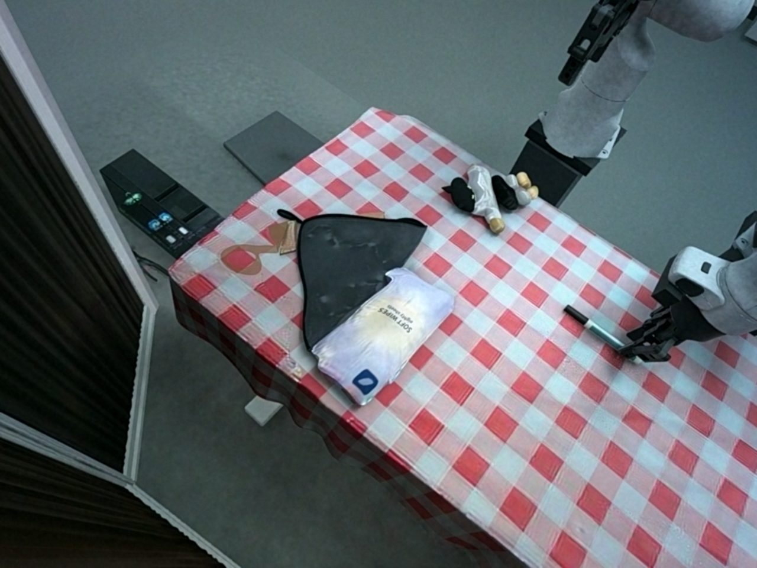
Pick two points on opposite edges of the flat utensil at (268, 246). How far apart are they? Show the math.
Real size ≈ 13.1 cm
Edge pixels: (228, 268), (296, 232)
Size in pixels = √((296 − 228)² + (268 − 232)²) = 77 px
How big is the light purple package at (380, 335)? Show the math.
Real size ≈ 21.7 cm
Edge pixels: (333, 384), (431, 285)
Size in pixels = √((431 − 333)² + (384 − 285)²) = 139 px
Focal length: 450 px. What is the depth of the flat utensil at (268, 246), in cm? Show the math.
Depth = focal length × real size / size in pixels = 450 × 13.1 / 77 = 76.6 cm
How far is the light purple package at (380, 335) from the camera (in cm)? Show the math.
Depth = focal length × real size / size in pixels = 450 × 21.7 / 139 = 70.3 cm
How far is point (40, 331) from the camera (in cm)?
73.3
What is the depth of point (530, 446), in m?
0.664
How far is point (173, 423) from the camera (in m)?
1.224
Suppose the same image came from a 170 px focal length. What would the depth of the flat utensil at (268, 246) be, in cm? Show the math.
Depth = focal length × real size / size in pixels = 170 × 13.1 / 77 = 28.9 cm
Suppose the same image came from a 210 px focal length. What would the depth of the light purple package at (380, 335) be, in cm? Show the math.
Depth = focal length × real size / size in pixels = 210 × 21.7 / 139 = 32.8 cm
